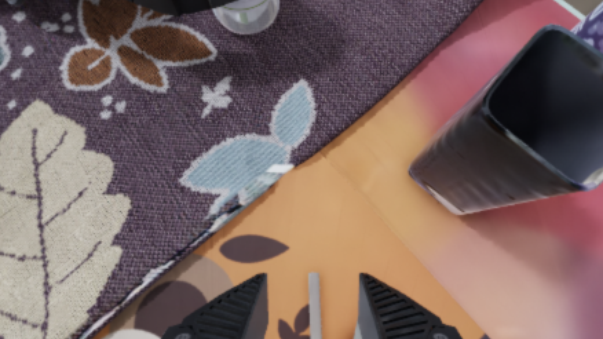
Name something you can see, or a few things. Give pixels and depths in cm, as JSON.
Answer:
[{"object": "black cutlery holder", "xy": [563, 104], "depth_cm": 17.8}]

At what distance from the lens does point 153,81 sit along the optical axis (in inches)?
11.55

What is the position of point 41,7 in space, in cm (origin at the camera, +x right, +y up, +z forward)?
(-25.4, 15.9, 32.4)

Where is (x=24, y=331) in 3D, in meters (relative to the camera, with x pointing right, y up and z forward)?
(-0.205, -0.120, 0.238)

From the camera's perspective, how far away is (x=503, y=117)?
0.219 metres

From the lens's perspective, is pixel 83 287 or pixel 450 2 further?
pixel 450 2

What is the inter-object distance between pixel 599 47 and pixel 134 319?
388 millimetres

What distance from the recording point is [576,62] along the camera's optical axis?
158 mm

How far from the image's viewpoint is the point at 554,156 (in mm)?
185

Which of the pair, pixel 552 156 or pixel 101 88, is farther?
pixel 101 88

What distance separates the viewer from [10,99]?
0.974ft

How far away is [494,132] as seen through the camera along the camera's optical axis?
0.145 metres

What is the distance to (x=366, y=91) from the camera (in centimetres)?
27.2

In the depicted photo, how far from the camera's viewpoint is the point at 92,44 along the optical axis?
30.9 cm

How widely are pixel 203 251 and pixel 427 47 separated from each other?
0.265 metres

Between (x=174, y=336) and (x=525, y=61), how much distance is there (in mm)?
223

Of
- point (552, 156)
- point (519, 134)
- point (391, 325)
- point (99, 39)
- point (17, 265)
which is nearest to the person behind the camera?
point (391, 325)

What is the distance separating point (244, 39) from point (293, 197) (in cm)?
15.9
